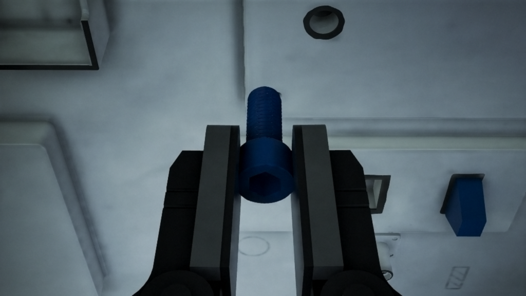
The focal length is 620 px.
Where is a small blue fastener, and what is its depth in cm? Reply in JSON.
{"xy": [269, 180], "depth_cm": 13.6}
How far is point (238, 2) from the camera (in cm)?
19.1
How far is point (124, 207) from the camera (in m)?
0.263
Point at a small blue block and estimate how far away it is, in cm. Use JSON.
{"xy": [467, 199], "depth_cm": 23.1}
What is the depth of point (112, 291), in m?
0.311
